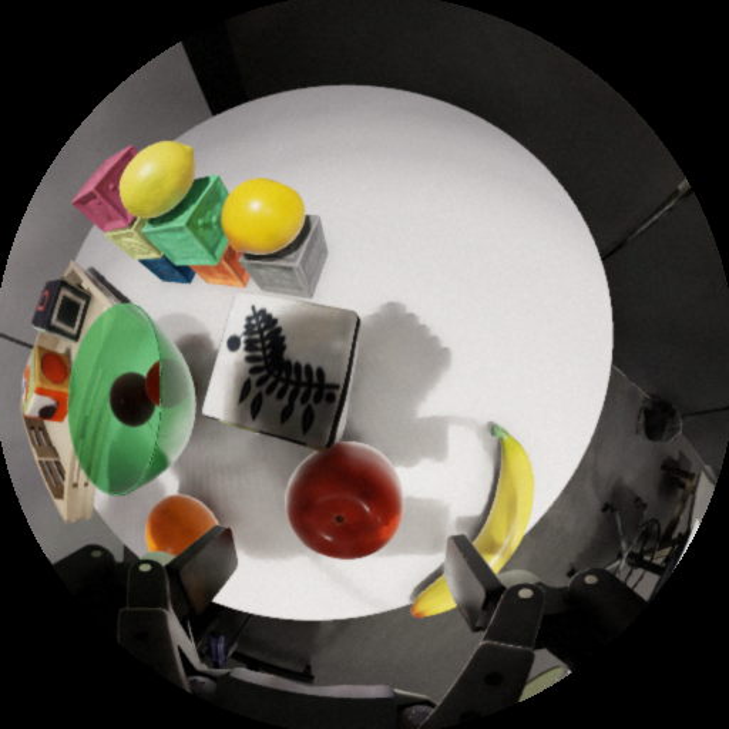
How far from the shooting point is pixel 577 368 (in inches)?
8.23

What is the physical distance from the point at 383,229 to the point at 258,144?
313 millimetres

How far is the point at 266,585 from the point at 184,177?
0.334 m

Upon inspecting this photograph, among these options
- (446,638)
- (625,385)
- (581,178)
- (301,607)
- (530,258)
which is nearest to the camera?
(301,607)

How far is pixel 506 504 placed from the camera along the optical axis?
0.514 feet

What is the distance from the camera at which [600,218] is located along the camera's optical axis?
0.452 meters

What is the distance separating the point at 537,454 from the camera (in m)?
0.191

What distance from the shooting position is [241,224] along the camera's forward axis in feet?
0.427

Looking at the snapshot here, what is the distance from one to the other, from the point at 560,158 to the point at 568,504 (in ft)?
4.522

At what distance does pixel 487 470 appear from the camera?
190mm

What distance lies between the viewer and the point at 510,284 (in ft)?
0.752

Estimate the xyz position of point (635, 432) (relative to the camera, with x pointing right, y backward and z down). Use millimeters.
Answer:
(1624, -873, 405)

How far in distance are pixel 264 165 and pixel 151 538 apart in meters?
0.452

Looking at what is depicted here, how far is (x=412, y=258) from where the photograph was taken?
23.4 centimetres

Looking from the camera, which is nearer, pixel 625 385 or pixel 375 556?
pixel 375 556

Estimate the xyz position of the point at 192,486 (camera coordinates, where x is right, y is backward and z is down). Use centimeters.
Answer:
(-16.2, -18.5, 11.5)

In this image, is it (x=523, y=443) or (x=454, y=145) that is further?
(x=454, y=145)
